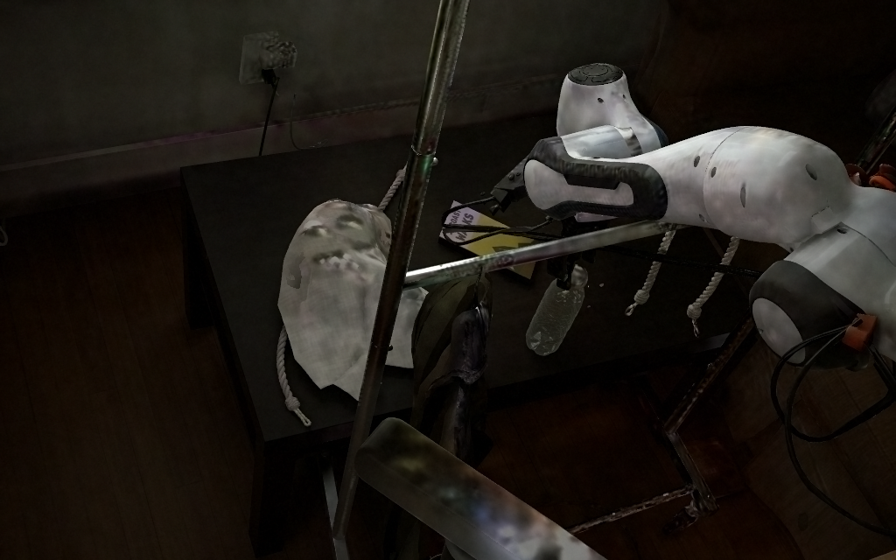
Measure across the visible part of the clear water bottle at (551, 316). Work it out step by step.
Physical size ≈ 5.9 cm
Endpoints: (537, 309), (570, 326)
Size in the image = sqrt((570 - 537)^2 + (326 - 309)^2) = 37 px
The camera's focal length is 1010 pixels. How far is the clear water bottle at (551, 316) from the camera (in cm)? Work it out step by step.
Distance = focal length * physical size / size in the image = 1010 * 5.9 / 37 = 161.1 cm
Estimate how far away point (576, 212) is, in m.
1.22
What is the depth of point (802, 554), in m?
2.02
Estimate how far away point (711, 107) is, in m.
2.12
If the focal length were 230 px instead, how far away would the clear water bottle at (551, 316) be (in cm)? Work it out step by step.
Distance = focal length * physical size / size in the image = 230 * 5.9 / 37 = 36.7 cm
